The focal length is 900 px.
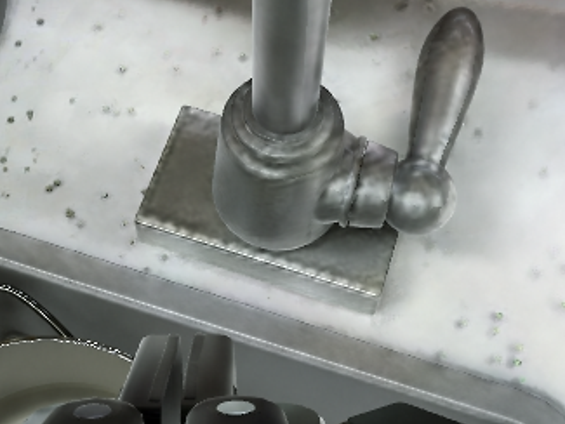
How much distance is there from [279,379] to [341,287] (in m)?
0.051

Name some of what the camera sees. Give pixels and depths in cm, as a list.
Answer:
- tap lever [459, 53]: 29.3 cm
- faucet [298, 44]: 22.3 cm

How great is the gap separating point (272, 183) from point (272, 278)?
2.36 inches

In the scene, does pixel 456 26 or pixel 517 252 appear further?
pixel 517 252

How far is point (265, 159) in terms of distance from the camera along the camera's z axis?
263 mm

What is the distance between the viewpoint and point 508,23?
1.223ft

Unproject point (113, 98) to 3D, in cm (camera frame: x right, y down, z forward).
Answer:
(-6.6, -4.5, 35.3)

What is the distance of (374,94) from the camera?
35.7 cm

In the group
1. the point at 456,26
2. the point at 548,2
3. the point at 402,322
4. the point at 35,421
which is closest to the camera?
the point at 35,421

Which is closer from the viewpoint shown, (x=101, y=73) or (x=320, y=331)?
(x=320, y=331)

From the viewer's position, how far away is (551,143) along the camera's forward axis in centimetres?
35.0

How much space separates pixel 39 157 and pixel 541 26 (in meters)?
0.208

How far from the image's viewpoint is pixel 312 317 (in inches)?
12.54

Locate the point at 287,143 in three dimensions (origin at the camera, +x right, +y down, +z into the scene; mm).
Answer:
(1, -20, 261)

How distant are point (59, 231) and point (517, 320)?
0.550 ft

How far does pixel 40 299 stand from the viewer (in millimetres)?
340

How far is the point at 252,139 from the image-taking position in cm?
26.4

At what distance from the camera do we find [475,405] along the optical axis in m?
0.305
